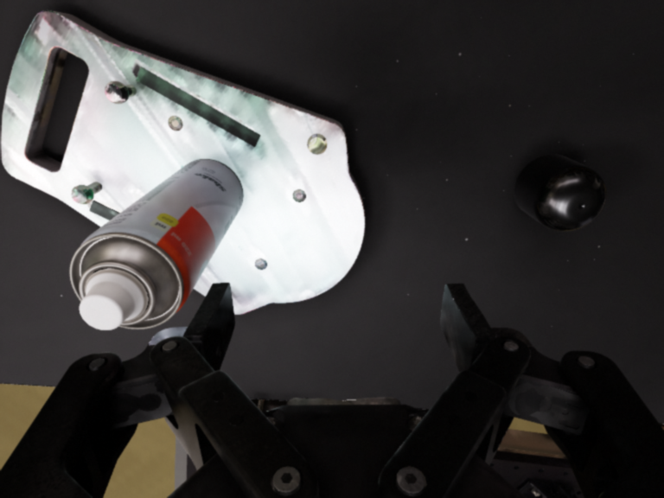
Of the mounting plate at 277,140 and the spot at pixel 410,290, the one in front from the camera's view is the mounting plate at 277,140.
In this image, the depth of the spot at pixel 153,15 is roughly 27.6 centimetres.
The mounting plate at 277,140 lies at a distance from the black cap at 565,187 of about 21.0 centimetres.
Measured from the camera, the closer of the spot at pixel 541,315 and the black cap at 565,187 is the black cap at 565,187.
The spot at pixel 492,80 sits 29.7 centimetres from the camera.
